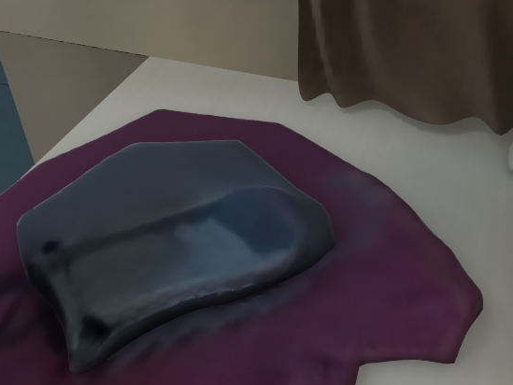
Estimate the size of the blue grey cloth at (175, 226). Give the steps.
True size ≈ 17.5 cm
Edges: (37, 291), (284, 177)
Size in the image = √((284 - 37)² + (291 - 177)²) = 272 px
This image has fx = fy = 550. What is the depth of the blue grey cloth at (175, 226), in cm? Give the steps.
Depth = focal length · true size / size in the image = 550 · 17.5 / 272 = 35.4 cm
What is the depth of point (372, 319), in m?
0.321
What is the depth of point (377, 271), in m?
0.336
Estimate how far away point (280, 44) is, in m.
0.537
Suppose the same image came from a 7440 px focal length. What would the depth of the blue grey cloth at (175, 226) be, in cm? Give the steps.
Depth = focal length · true size / size in the image = 7440 · 17.5 / 272 = 478.7 cm
